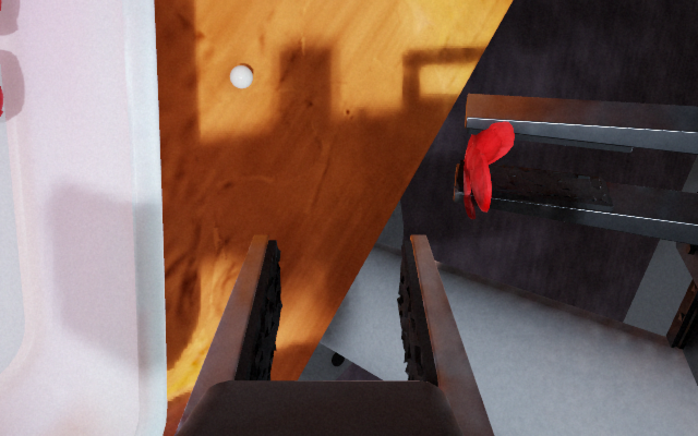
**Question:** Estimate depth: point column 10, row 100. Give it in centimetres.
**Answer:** Point column 10, row 100 sits about 21.0cm away.

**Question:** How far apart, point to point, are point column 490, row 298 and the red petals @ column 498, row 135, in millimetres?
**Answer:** About 415mm apart.

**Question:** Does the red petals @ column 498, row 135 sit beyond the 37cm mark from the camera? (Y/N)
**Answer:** N

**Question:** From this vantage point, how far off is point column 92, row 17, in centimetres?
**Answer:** Point column 92, row 17 sits about 17.6cm away.

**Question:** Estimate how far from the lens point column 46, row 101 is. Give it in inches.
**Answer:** Roughly 7.9in.

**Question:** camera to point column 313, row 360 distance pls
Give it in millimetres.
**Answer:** It's roughly 959mm from the lens.

